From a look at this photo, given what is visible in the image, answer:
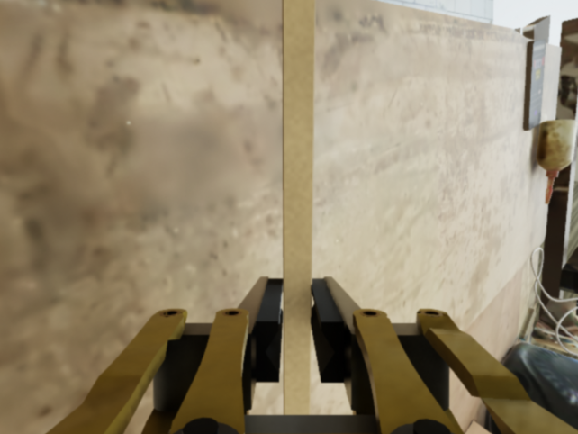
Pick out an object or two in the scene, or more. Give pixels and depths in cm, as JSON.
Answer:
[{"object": "yellowish glue bottle", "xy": [555, 158], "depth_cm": 72.0}, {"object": "dark phone", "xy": [531, 88], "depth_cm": 66.0}, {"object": "beige wooden strip", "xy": [297, 214], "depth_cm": 15.9}]

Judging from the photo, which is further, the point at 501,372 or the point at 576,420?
the point at 576,420

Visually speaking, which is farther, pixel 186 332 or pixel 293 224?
pixel 293 224

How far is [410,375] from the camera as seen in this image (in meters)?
0.065

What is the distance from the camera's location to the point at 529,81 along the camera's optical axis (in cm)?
65.4

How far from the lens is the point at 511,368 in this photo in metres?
0.751

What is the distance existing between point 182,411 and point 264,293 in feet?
0.312

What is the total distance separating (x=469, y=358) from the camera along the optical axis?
0.072m

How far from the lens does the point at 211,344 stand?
0.080 meters

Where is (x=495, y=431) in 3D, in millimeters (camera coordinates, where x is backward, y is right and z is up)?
(-760, 454, -473)

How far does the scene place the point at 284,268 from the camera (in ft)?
0.539

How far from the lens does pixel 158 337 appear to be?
8.5cm

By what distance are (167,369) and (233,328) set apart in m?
0.026

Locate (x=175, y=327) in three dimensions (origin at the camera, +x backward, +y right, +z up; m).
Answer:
(-0.092, -0.030, -0.029)

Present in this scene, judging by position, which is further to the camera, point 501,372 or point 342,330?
point 342,330

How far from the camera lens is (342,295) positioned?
0.463 feet

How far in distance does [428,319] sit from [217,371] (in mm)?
63

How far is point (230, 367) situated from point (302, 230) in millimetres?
97
